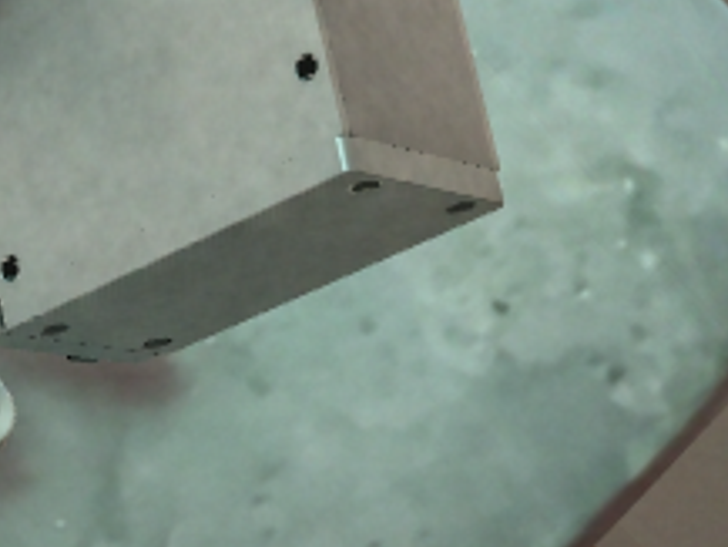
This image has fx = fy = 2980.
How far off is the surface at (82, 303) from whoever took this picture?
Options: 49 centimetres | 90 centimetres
49 centimetres
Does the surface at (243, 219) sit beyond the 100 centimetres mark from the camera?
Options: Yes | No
No
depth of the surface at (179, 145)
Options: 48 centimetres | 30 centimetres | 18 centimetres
48 centimetres
